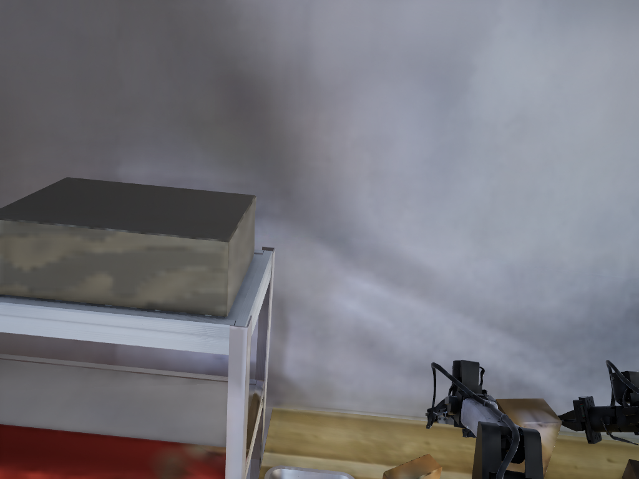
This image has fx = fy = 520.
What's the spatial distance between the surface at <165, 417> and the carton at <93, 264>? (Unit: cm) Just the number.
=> 44.6
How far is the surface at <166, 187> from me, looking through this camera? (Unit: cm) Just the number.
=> 106.9
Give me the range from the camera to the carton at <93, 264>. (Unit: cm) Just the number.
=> 84.8
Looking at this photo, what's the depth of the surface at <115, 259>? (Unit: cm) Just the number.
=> 84.2
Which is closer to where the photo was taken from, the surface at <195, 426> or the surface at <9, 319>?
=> surface at <9, 319>
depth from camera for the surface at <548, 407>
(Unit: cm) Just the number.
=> 122.3
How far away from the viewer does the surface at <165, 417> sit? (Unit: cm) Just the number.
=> 112.5
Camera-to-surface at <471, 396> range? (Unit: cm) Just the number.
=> 98.0
